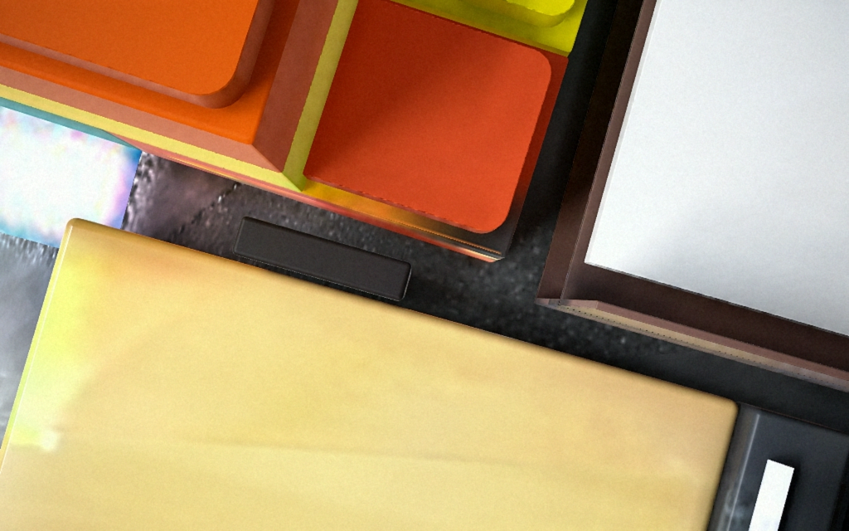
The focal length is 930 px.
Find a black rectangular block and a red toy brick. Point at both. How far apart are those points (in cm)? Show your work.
Black rectangular block: at (371, 266), depth ~ 34.2 cm
Red toy brick: at (388, 158), depth ~ 38.5 cm
Offset in the image plane ~ 4.5 cm
Depth offset = 38.5 - 34.2 = 4.3 cm
Total distance = sqrt(offset in the image plane**2 + depth offset**2) = sqrt(4.5**2 + 4.3**2) = 6.2 cm
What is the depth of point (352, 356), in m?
0.415
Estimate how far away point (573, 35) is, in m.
0.406
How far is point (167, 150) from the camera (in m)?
0.403
